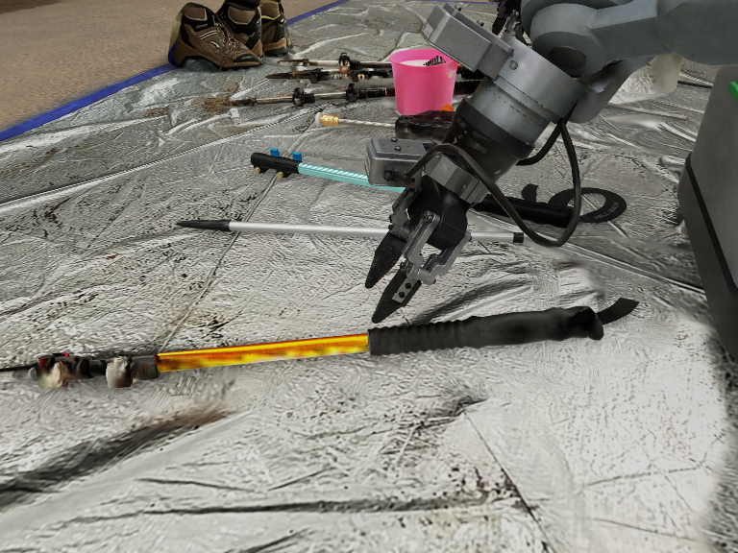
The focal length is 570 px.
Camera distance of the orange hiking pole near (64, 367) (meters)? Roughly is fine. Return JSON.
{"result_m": 0.52}
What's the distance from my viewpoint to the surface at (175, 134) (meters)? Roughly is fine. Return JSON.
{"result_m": 1.13}
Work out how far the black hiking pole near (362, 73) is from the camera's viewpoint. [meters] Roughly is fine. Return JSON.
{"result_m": 1.38}
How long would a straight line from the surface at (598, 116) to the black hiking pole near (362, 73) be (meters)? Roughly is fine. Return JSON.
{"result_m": 0.55}
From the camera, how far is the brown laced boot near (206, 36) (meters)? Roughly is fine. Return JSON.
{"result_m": 1.51}
